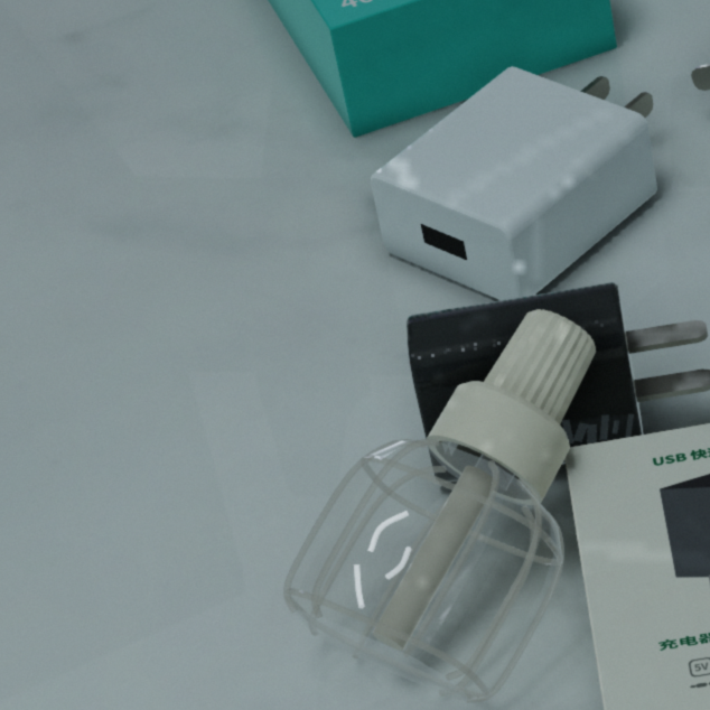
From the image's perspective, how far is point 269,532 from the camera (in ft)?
2.30

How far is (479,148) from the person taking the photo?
752mm

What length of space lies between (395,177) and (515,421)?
0.368 feet

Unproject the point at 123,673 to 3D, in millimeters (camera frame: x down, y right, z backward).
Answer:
(62, -45, -676)

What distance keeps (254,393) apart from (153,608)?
66mm

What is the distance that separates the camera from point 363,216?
0.78 m

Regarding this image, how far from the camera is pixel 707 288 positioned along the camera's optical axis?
2.418 feet

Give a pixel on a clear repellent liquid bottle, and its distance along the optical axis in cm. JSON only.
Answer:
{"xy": [402, 531], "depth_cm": 64.6}

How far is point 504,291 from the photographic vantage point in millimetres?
741

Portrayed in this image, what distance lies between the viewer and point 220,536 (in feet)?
2.31

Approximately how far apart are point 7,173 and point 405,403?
141mm

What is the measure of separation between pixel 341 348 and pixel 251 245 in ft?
0.15

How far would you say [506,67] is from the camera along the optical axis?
0.81 metres

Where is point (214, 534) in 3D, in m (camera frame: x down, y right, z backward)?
(0.037, -0.029, -0.703)

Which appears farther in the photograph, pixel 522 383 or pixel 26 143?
pixel 26 143

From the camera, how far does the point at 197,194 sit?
797 mm
